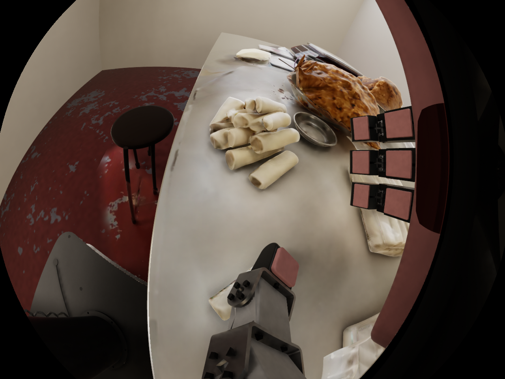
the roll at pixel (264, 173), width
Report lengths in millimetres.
25 mm.
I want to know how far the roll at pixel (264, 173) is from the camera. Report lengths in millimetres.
190 mm.
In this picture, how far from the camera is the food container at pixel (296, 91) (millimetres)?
339 mm.
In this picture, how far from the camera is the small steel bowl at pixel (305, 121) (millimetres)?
306 mm.
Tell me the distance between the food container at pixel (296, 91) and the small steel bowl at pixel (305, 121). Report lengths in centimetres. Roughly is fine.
9 cm.
